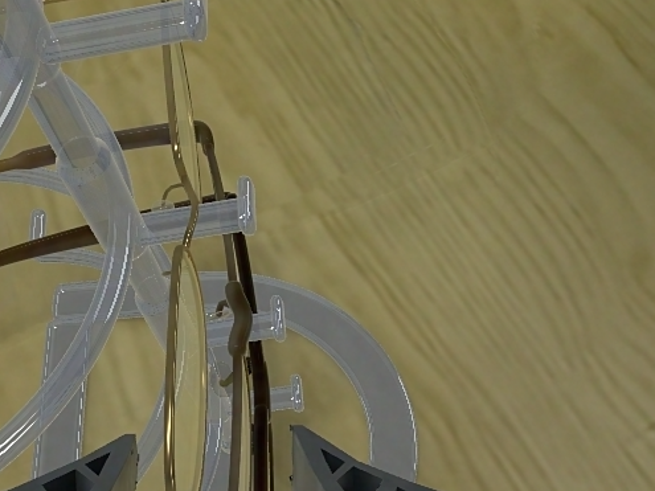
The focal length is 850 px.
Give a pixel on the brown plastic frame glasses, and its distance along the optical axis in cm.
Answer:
[262,396], 26.9 cm

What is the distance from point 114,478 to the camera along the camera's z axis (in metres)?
0.09

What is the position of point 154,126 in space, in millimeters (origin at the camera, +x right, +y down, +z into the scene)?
(-53, -37, 258)

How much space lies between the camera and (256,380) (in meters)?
0.27

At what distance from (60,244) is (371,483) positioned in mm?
226

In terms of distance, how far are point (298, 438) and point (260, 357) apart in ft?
0.53

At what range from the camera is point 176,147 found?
177 millimetres

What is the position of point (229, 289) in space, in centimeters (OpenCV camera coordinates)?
(-2.6, 1.2, 22.8)

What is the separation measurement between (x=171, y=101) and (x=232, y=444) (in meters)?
0.08

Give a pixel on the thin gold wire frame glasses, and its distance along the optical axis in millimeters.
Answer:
(187, 328), 165 millimeters

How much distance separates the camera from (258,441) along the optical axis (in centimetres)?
25.7

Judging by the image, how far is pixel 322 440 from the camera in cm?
11.2

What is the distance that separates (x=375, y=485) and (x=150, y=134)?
0.18 meters

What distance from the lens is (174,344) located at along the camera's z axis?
0.15 m

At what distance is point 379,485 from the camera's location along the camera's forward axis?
97 millimetres

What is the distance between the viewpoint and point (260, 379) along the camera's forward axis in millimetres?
272
